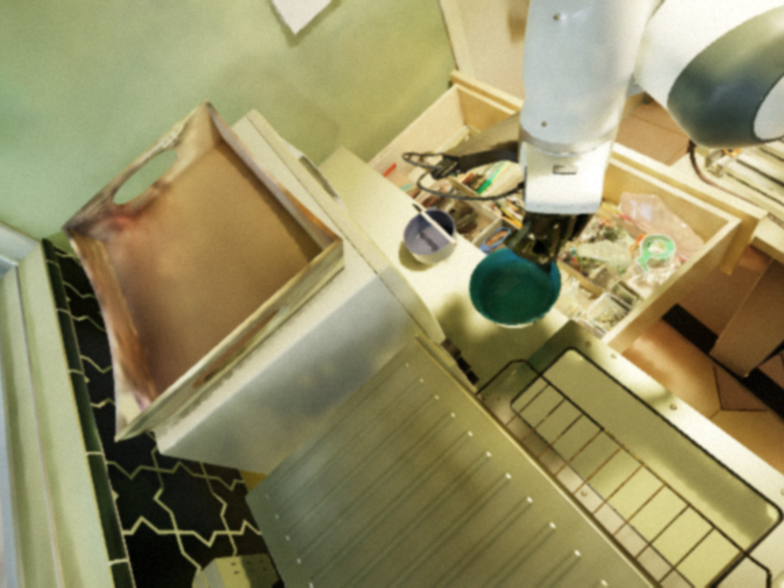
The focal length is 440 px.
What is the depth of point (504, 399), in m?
0.663
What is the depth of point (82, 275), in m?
0.938
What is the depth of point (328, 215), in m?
0.656
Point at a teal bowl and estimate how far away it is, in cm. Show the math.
Position in the image: (520, 300)
Edge pixels: (471, 276), (555, 302)
Size in pixels = √((555 − 471)² + (302 − 276)²) = 88 px
Real size ≈ 11.5 cm
Distance from the camera = focal length × real size ÷ size in pixels = 440 × 11.5 ÷ 88 = 57.5 cm
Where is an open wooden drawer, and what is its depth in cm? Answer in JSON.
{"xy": [708, 211], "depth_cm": 81.0}
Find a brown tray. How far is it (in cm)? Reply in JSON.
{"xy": [183, 266], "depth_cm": 72.7}
